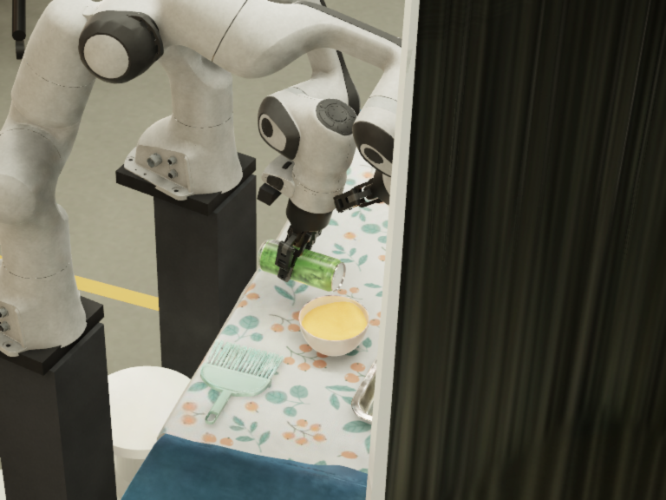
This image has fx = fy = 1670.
The z-distance from the camera to the green can at x=313, y=273 is 2.8 metres.
Going straight from the green can at x=313, y=273 to the bowl at x=349, y=327 covers 0.1 metres.
The nearer to the camera, of the surface at x=240, y=241 and the mint green brush at x=238, y=378, is the mint green brush at x=238, y=378.
The camera sees the bowl at x=349, y=327 at a depth of 2.8 metres.
